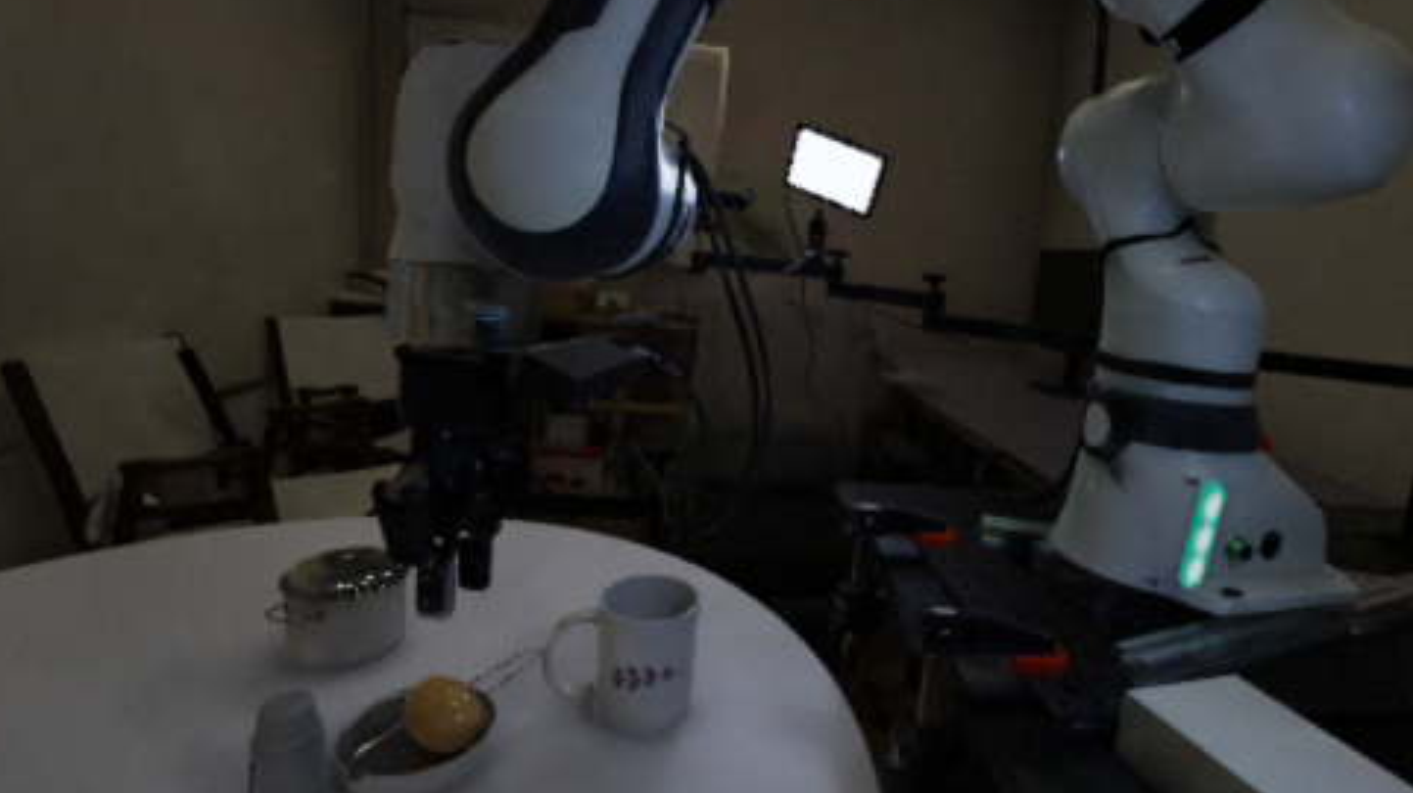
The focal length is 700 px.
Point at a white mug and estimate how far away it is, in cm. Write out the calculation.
Pixel: (624, 697)
Opposite edges: (544, 654), (696, 654)
Size in the image = 696 - 544 = 152 px
Real size ≈ 11.9 cm
Distance = focal length * real size / size in the image = 700 * 11.9 / 152 = 54.8 cm
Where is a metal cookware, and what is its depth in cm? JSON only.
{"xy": [365, 565], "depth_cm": 61.2}
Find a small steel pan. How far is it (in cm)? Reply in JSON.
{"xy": [368, 735], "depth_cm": 51.4}
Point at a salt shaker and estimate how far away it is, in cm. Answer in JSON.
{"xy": [295, 741], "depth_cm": 43.6}
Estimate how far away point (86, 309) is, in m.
1.603
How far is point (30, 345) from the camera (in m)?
1.480
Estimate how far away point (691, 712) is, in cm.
58.2
